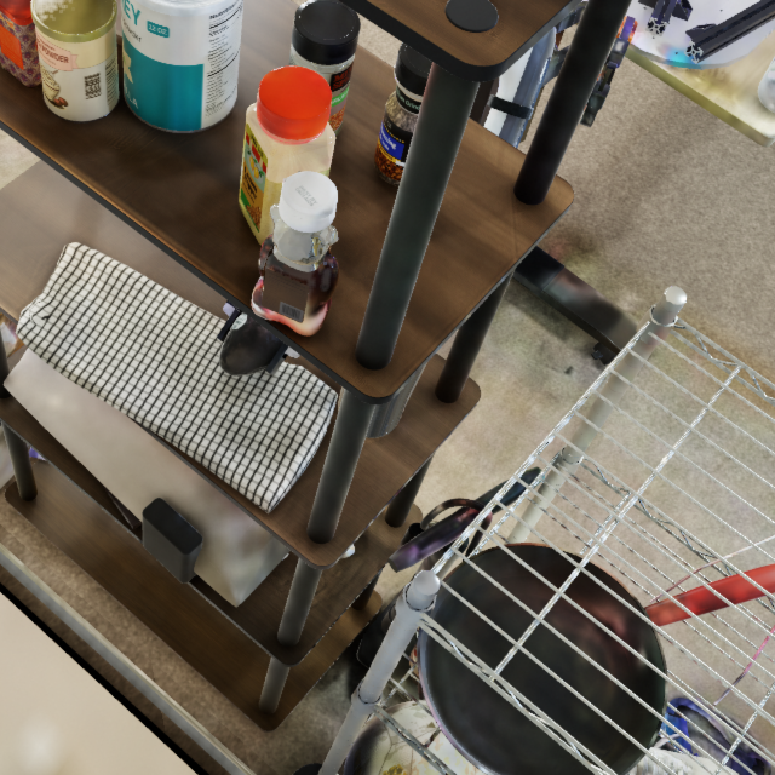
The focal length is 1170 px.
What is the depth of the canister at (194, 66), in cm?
98.7
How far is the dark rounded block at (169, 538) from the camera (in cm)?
151.1
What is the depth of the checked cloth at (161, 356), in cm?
134.3
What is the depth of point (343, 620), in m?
1.914
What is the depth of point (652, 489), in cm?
208.8
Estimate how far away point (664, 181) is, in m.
2.438
